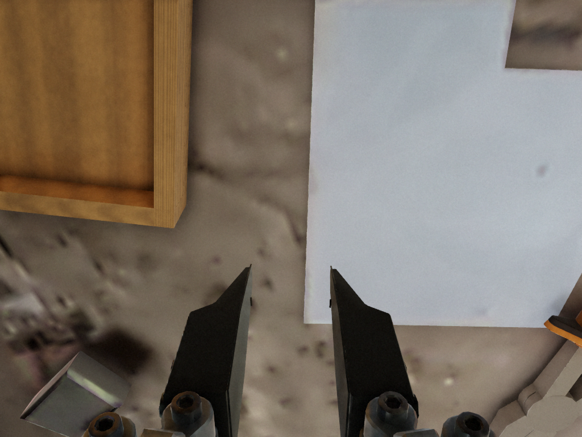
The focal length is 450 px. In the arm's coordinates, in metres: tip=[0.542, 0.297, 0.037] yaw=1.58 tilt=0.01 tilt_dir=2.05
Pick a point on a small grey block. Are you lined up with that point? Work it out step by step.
Small grey block: pixel (80, 402)
Going straight down, the gripper lands at: (289, 197)
Offset right in the image ≈ -0.110 m
Offset up in the image ≈ -0.110 m
Image right, in the arm's axes = (cos(yaw), sin(yaw)) = (cos(1.58), sin(1.58)) = (-0.009, 1.000)
Image up, in the arm's axes = (-sin(yaw), cos(yaw)) = (-1.000, -0.009)
Move = offset right * image right + offset up * image up = -0.110 * (-0.009, 1.000) + (-0.110) * (-1.000, -0.009) = (0.111, -0.109) m
New position = tip + move = (0.542, 0.297) + (0.111, -0.109) = (0.653, 0.188) m
Length of the move = sqrt(0.111^2 + (-0.109)^2) = 0.156 m
Lined up (within 0.02 m)? 0.156 >= 0.02, so no
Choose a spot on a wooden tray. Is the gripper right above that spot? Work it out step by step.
Wooden tray: pixel (165, 108)
Going straight down, the gripper lands at: (289, 197)
Offset right in the image ≈ -0.045 m
Offset up in the image ≈ 0.044 m
Image right, in the arm's axes = (cos(yaw), sin(yaw)) = (cos(1.58), sin(1.58)) = (-0.009, 1.000)
Image up, in the arm's axes = (-sin(yaw), cos(yaw)) = (-1.000, -0.009)
Move = offset right * image right + offset up * image up = -0.045 * (-0.009, 1.000) + 0.044 * (-1.000, -0.009) = (-0.044, -0.045) m
New position = tip + move = (0.542, 0.297) + (-0.044, -0.045) = (0.498, 0.252) m
Length of the move = sqrt((-0.044)^2 + (-0.045)^2) = 0.063 m
Lined up (within 0.02 m)? 0.063 >= 0.02, so no
